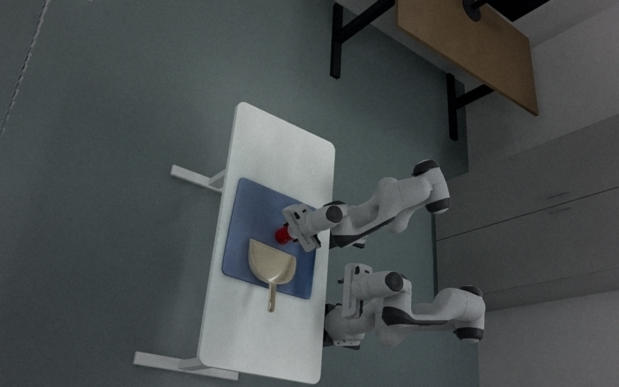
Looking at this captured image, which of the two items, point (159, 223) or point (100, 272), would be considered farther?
point (159, 223)

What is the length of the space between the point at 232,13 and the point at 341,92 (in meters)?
0.943

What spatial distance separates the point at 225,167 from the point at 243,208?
960 mm

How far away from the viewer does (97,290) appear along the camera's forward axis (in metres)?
2.606

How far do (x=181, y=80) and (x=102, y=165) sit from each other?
729 millimetres

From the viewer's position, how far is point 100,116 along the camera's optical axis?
2868 mm

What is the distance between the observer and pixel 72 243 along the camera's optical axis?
259.9cm

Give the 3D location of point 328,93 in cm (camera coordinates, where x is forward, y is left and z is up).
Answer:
(398.3, -13.3, 69.9)

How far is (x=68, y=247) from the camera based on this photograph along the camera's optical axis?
8.466 ft

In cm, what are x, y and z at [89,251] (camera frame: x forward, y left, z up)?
(263.6, 101.6, -26.7)

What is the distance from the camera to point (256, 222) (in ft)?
7.723

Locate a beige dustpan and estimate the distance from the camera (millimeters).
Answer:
(280, 267), 2358 millimeters

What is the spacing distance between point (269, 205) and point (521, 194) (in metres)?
2.003

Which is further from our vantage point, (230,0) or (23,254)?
(230,0)

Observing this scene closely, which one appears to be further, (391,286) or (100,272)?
(100,272)

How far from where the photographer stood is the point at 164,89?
3.152 meters

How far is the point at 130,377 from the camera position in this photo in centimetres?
258.3

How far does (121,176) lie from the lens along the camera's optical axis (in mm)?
2843
